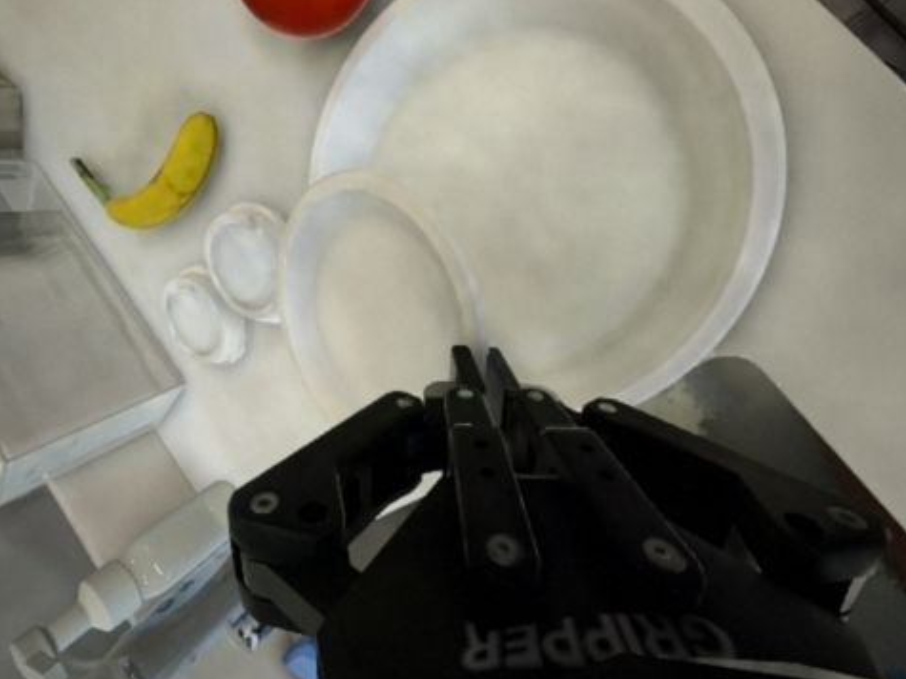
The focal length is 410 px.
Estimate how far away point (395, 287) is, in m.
0.20
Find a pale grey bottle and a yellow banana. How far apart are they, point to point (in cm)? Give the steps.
Pale grey bottle: pixel (180, 531), depth: about 37.1 cm
Yellow banana: pixel (157, 206), depth: about 32.8 cm
Gap in the image plane: about 27.9 cm
Depth gap = 37.1 - 32.8 = 4.3 cm
Total distance = sqrt(gap in the image plane^2 + depth gap^2) = sqrt(27.9^2 + 4.3^2) = 28.2 cm
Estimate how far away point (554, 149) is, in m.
0.20
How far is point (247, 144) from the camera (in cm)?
29.4
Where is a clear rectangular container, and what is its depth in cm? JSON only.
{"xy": [25, 384], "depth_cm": 33.6}
